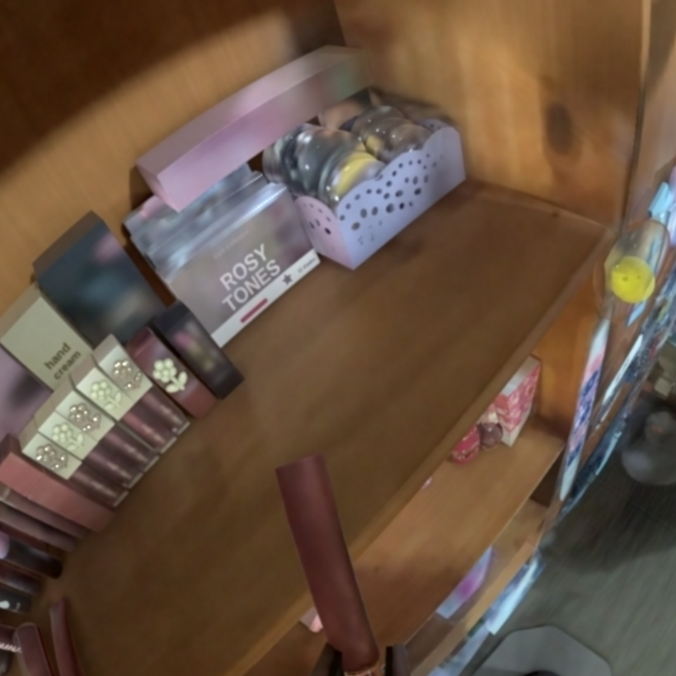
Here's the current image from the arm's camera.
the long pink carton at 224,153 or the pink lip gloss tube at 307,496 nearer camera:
The pink lip gloss tube
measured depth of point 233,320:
0.356 m
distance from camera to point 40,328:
0.265 m
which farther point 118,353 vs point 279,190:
Point 279,190
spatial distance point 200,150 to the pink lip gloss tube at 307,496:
0.264 m
